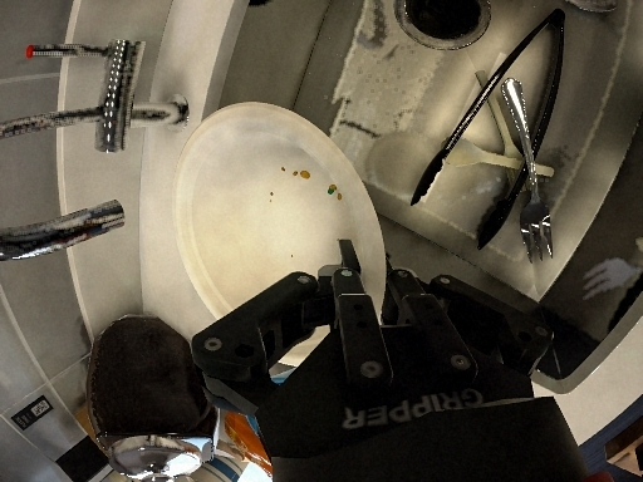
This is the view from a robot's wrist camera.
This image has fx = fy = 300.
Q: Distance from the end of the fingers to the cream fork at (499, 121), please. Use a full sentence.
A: The Euclidean distance from the gripper fingertips to the cream fork at (499, 121) is 9.9 inches.
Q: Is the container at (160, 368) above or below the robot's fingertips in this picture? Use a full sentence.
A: In the picture, the container at (160, 368) is below the robot's fingertips.
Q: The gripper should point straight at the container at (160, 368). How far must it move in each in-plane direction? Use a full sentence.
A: You point straight at the container at (160, 368) after moving 8.9 inches to the left and 8.1 inches down.
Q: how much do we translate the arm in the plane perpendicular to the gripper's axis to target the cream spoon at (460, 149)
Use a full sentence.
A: For a straight-on approach to the cream spoon at (460, 149), shift the end effector 5.9 inches to the right and 1.9 inches up.
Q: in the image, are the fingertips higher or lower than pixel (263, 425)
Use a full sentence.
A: The fingertips are higher in the image.
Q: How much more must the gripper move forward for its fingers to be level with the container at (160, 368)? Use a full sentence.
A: The forward distance from the fingertips along the tool axis to the container at (160, 368) is 3.6 inches.
